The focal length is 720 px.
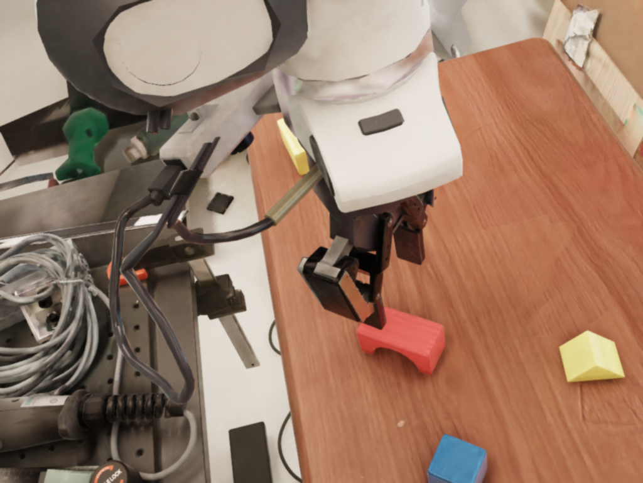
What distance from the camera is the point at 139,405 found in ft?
1.92

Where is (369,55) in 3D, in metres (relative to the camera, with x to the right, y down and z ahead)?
(0.023, -0.087, 0.338)

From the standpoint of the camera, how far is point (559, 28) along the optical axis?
2.593 ft

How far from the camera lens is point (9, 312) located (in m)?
0.70

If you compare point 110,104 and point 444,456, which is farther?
point 444,456

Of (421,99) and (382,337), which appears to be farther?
(382,337)

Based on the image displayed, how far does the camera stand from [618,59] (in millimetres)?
697

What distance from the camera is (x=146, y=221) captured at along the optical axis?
76.3cm

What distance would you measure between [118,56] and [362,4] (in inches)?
4.25

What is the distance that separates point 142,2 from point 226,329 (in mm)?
563

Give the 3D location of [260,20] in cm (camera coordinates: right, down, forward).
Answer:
(-2.5, -9.1, 29.7)

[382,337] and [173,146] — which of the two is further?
[382,337]

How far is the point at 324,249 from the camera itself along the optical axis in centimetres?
44.4

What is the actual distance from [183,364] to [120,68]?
13.3 cm

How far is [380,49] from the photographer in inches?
13.31

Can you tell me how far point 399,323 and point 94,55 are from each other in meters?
0.33

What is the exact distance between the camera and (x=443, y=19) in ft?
3.96
